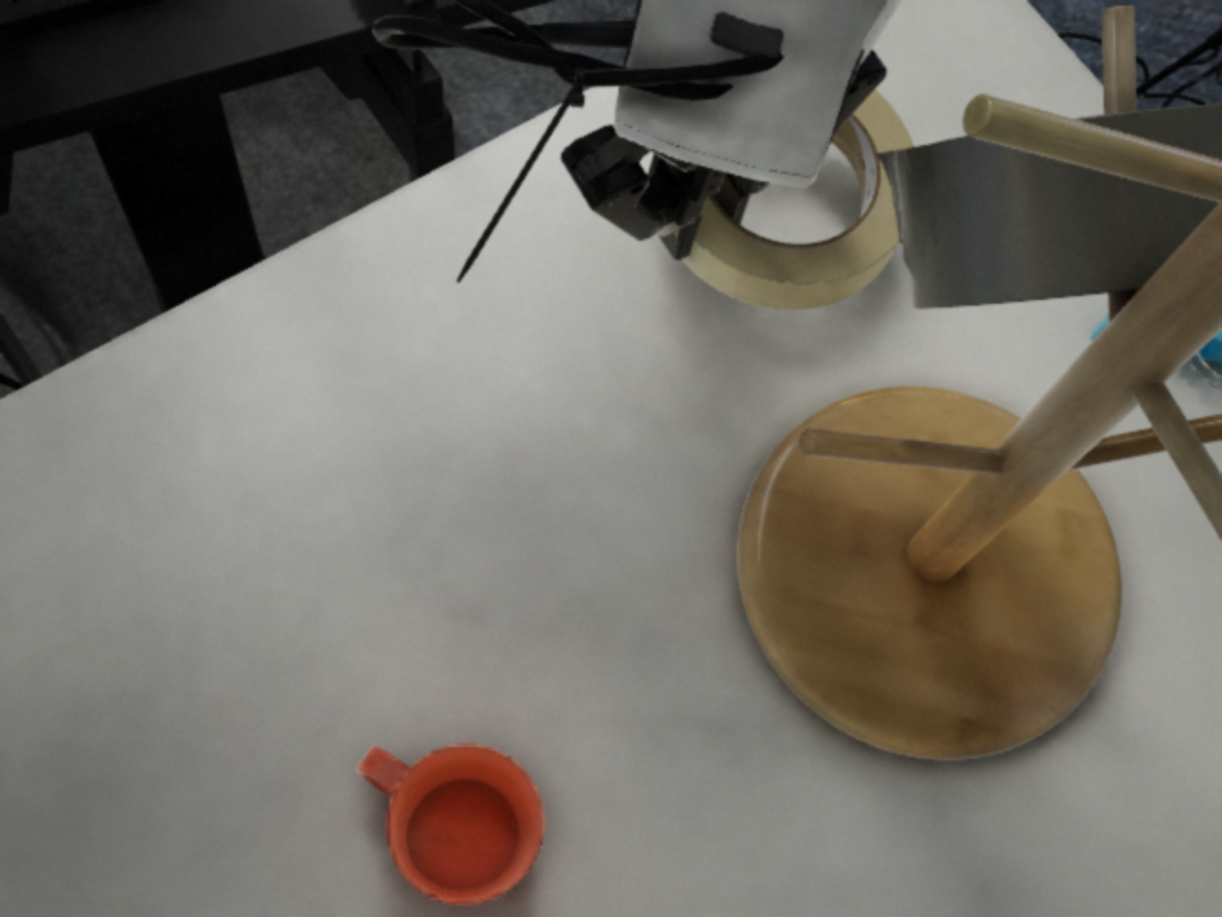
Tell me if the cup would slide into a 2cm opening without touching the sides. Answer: no
